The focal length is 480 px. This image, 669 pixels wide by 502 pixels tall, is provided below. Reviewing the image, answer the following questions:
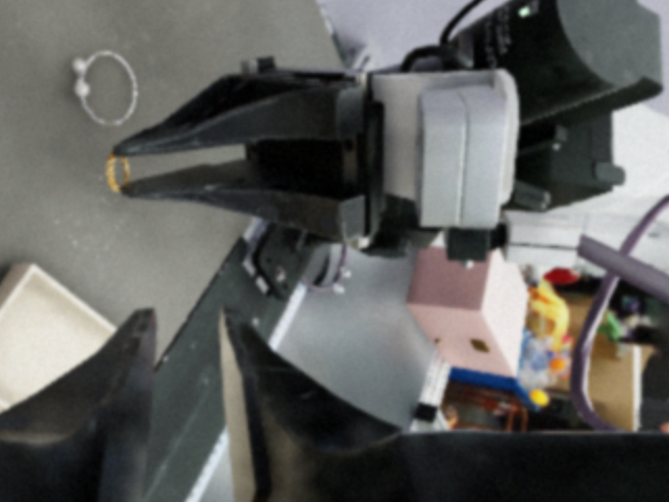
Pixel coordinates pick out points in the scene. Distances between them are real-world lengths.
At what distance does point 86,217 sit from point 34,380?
0.410 feet

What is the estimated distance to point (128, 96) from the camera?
36.6 cm

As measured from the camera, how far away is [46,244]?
0.305 metres

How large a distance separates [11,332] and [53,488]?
0.302 metres

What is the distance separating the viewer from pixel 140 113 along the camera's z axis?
37.9 centimetres

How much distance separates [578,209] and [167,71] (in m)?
0.323

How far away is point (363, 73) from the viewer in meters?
0.210

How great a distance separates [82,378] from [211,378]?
0.402 metres

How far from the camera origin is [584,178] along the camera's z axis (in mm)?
328

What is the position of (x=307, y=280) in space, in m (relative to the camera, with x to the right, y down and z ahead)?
(-0.047, 0.034, 0.595)

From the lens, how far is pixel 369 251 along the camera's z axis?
0.485 meters

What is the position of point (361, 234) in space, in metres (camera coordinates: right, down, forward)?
(0.006, -0.008, 0.233)

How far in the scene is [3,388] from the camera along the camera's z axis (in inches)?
10.85

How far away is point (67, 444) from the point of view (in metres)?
0.051

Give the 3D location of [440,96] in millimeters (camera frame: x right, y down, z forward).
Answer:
(30, -53, 182)

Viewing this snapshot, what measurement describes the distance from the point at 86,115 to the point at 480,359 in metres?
0.807

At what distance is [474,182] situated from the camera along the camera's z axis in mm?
172
